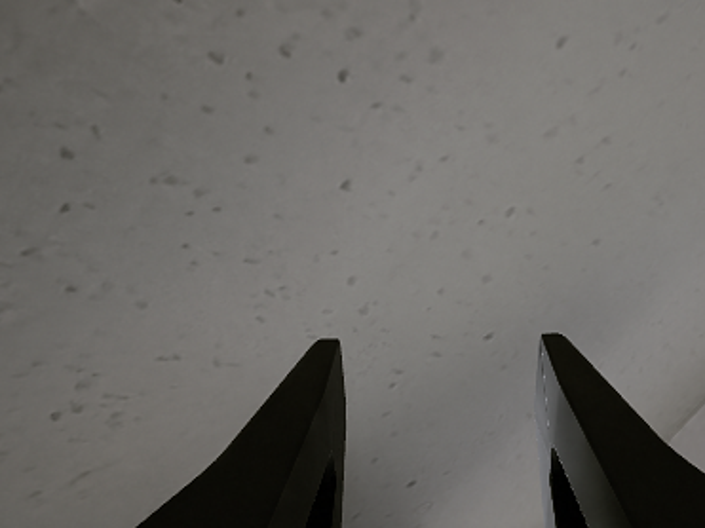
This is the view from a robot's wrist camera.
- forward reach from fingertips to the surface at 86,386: 63 millimetres
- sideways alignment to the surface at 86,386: left: 82 millimetres
